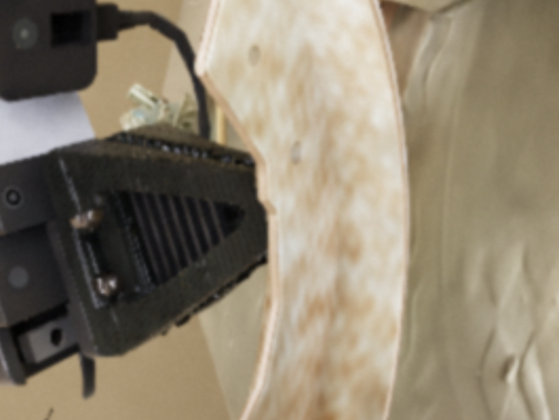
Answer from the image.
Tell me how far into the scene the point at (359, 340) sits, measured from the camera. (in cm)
Roughly 19.7 centimetres.
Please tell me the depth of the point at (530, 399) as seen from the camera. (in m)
Roughly 0.279 metres.
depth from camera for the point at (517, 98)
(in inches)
Roughly 12.4 inches.
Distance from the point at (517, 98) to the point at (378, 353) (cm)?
Roughly 16.4 centimetres.
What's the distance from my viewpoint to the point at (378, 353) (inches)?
Roughly 7.6 inches.
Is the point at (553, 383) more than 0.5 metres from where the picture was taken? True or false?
False.
